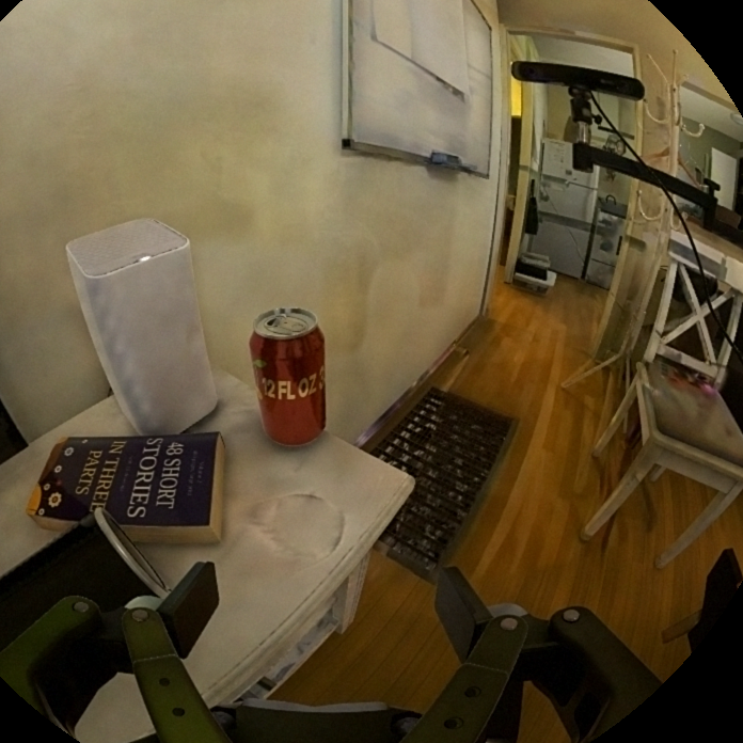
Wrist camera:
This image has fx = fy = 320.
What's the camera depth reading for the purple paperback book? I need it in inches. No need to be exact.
9 inches

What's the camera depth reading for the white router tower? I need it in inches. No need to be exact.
9 inches

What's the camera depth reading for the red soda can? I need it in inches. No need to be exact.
10 inches

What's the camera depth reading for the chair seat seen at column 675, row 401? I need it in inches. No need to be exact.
21 inches

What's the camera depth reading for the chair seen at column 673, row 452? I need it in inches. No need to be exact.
18 inches

